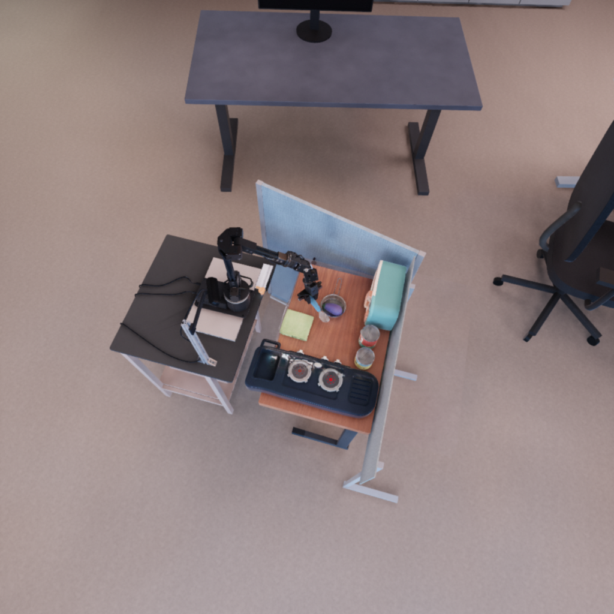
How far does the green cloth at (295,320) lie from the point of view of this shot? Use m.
1.61m
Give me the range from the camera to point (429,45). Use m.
2.36m
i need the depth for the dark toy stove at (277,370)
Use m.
1.48m
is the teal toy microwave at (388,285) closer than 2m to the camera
Yes
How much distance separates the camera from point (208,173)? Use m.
2.86m
